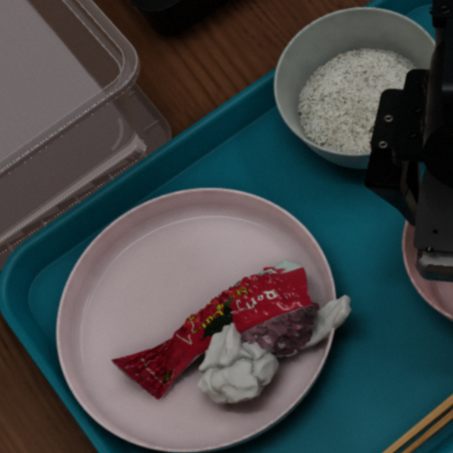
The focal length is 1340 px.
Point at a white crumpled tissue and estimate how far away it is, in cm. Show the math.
Position in the image: (235, 372)
Edges: (205, 354), (269, 382)
Apparent span = sqrt((269 - 205)^2 + (382 - 354)^2) = 70 px
True span: about 4.4 cm
Distance from the camera = focal length * true span / apparent span = 1340 * 4.4 / 70 = 84.2 cm
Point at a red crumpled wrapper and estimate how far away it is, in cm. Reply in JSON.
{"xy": [268, 291], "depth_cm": 85.1}
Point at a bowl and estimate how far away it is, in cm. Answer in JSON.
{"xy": [319, 46], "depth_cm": 95.2}
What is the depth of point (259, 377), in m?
0.845
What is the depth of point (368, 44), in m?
0.964
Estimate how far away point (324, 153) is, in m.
0.903
